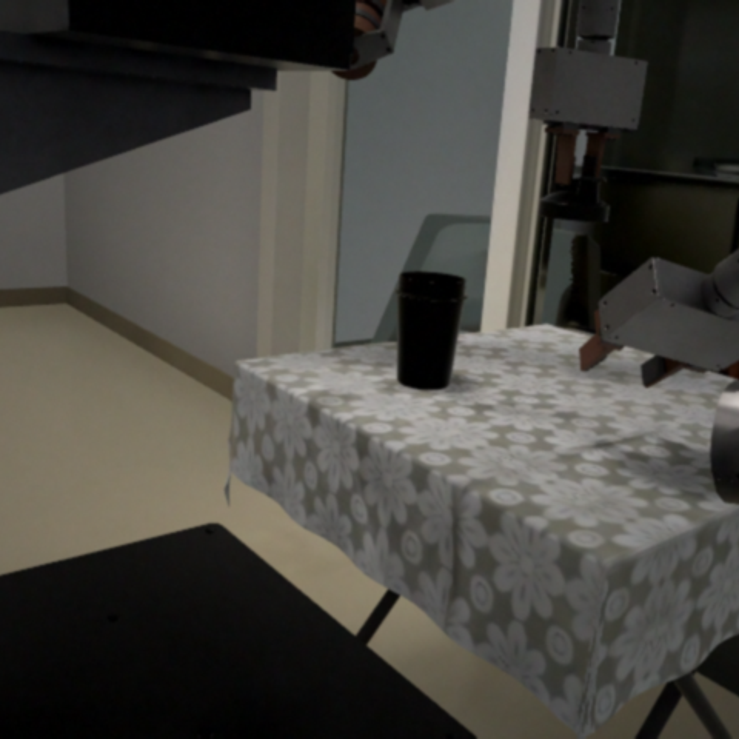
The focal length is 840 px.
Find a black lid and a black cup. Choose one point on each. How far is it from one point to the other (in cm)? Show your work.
Black lid: pixel (581, 191), depth ≈ 104.8 cm
Black cup: pixel (425, 347), depth ≈ 99.5 cm
Gap in the image plane ≈ 27.6 cm
Depth gap = 104.8 − 99.5 = 5.3 cm
Straight-line distance = √(gap in the image plane² + depth gap²) = √(27.6² + 5.3²) = 28.1 cm
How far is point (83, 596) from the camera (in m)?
0.831
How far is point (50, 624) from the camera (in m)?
0.782
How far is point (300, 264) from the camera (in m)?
2.391
